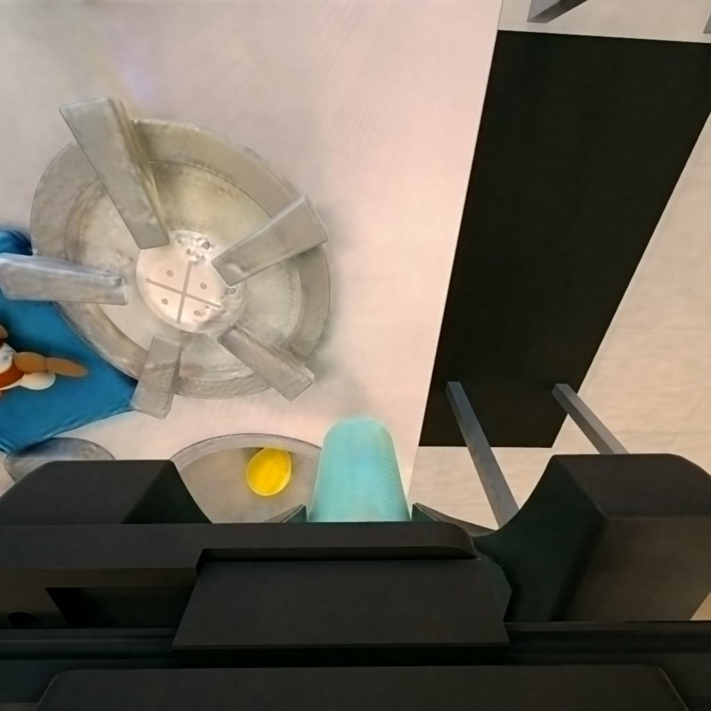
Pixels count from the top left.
Out of point <434, 246> and point <575, 333>, which one is the farther away? point <575, 333>
Out of point <95, 400> and point <513, 132>, which one is the farther away? point <513, 132>
distance camera point <657, 130>
Answer in centimetres. roughly 56.7 cm
From the camera, how far is point <482, 450> (centimetres)? roughly 64.4 cm
does point <464, 423> sit further than 100 cm away from the lens no
How far is point <482, 450> from point <575, 333> (centimetres)? roughly 35.1 cm
How far apart, point to point, are point <434, 246> and point <657, 130> (centimetres)? roughly 68.0 cm
